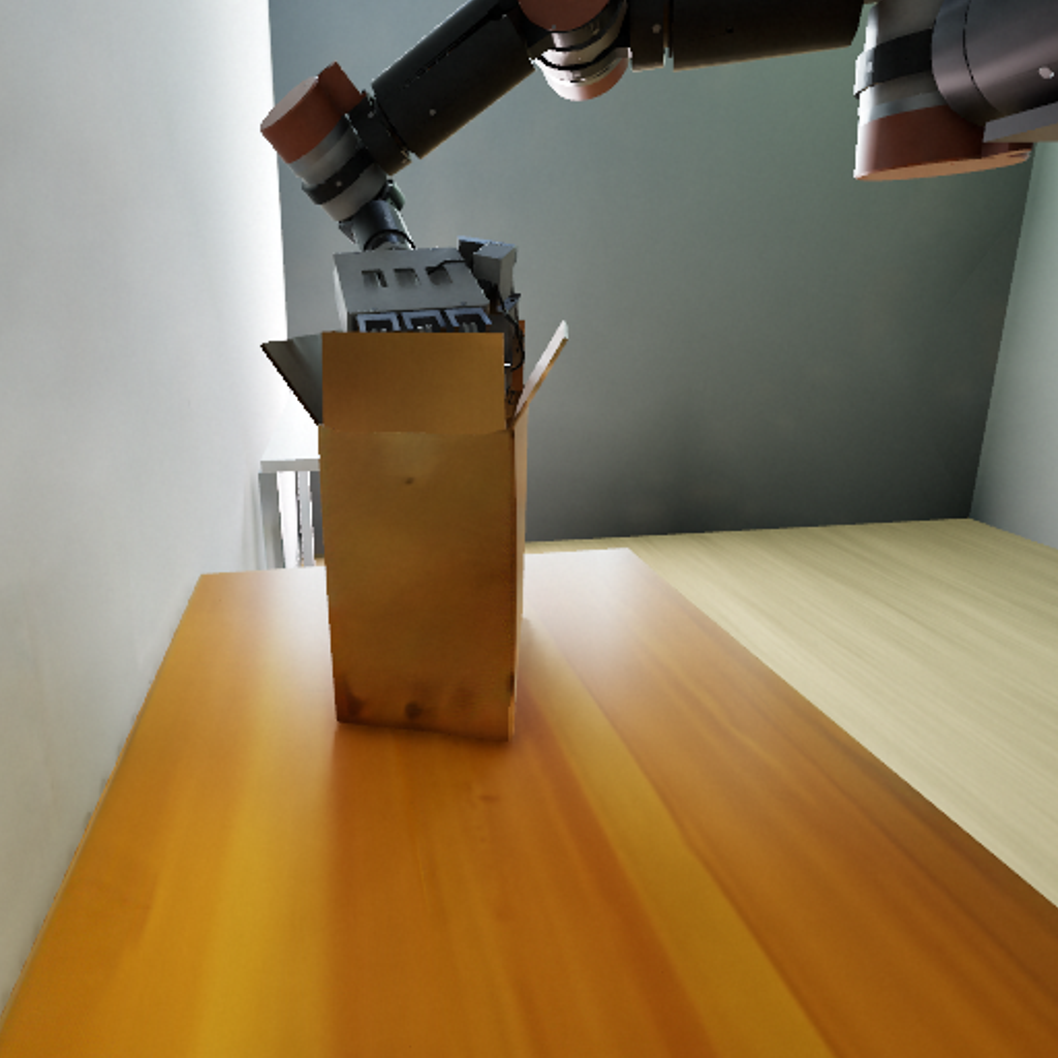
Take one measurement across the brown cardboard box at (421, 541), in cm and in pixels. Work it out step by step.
Real size ≈ 27.2 cm
Edges: (414, 333), (428, 731)
Size in pixels = √((428 - 414)² + (731 - 333)²) = 398 px
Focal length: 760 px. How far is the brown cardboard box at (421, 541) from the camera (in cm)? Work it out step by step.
Distance = focal length × real size / size in pixels = 760 × 27.2 / 398 = 51.9 cm
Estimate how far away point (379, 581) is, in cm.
50.8
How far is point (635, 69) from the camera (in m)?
0.68
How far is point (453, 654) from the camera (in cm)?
51.1
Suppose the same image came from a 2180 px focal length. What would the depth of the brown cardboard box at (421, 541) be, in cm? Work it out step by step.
Distance = focal length × real size / size in pixels = 2180 × 27.2 / 398 = 149.0 cm
